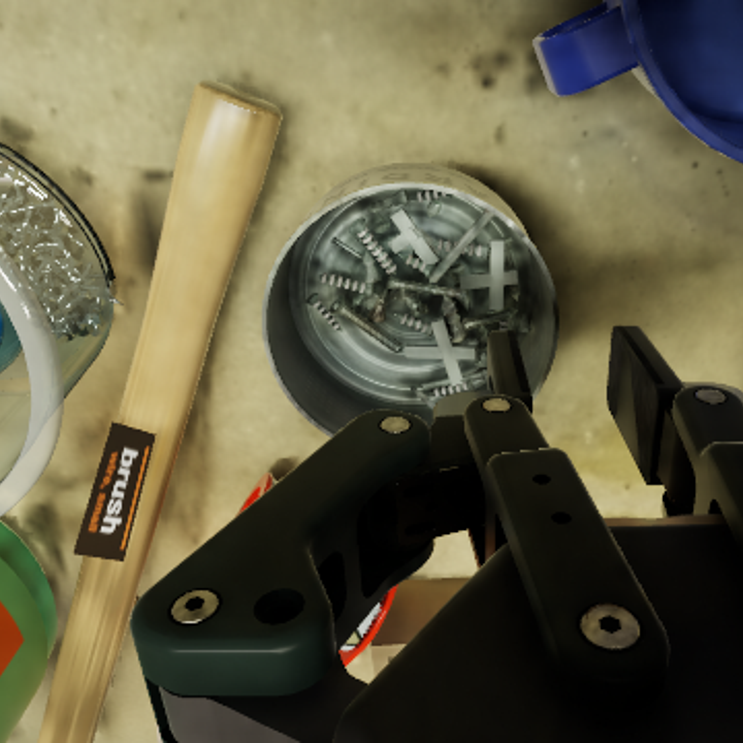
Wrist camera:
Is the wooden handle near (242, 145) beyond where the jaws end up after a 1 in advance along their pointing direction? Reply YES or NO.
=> YES.
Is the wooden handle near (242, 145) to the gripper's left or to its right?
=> Easy: left.
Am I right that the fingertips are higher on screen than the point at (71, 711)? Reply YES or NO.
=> YES.
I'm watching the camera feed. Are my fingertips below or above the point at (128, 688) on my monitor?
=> The fingertips appear above the point at (128, 688) in the 2D image.
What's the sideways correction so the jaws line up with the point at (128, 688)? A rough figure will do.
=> Best guess: 6 in to the left.
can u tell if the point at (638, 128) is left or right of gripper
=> Right, I think.
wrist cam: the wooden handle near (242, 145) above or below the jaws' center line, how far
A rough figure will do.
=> That's 2 in up, gripper frame.
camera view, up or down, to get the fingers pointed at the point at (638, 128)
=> Up.
